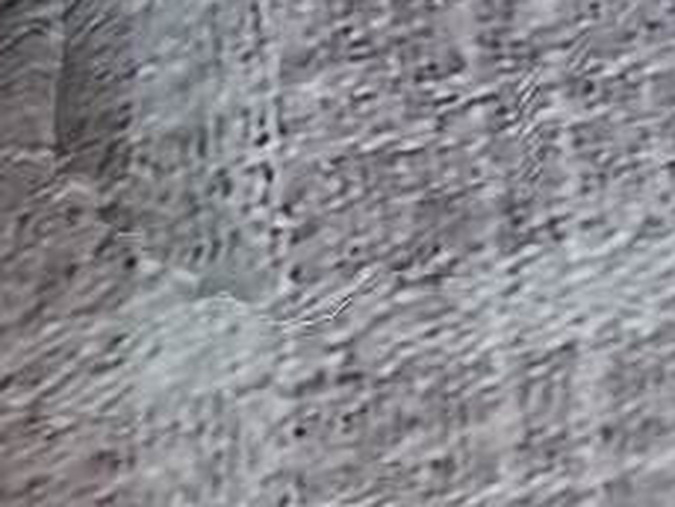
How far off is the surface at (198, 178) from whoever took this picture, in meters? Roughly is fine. 0.43 meters
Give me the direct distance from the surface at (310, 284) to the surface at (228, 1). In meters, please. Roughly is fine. 0.03 meters
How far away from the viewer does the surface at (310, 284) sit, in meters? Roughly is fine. 0.42 meters
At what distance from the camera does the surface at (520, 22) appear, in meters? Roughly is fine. 0.43 meters
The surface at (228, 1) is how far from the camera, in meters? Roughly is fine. 0.44 meters
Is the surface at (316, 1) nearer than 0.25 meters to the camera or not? no
